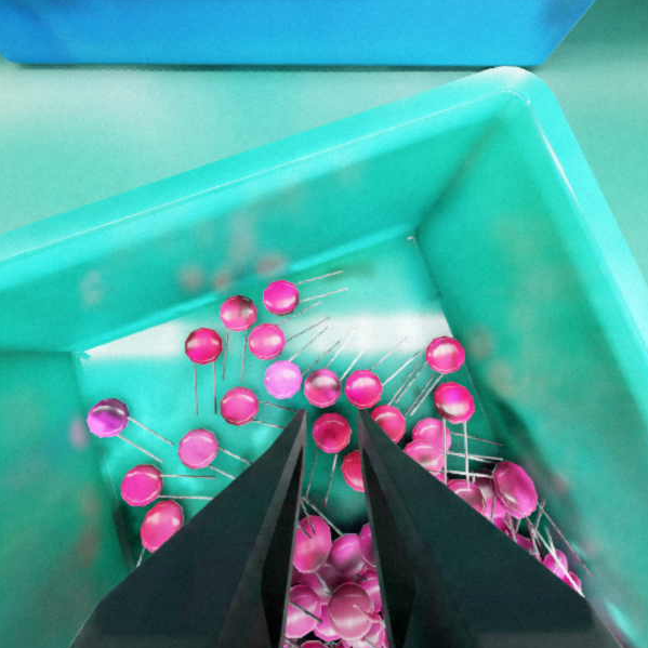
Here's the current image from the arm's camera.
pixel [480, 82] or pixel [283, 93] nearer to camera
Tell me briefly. Weighing pixel [480, 82] against pixel [283, 93] for camera distance, the nearer is pixel [480, 82].
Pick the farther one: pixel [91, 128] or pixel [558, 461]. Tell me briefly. Of the two, pixel [91, 128] and pixel [558, 461], the farther is pixel [91, 128].
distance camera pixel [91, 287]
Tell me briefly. Pixel [91, 287] lies at roughly 77 mm from the camera.
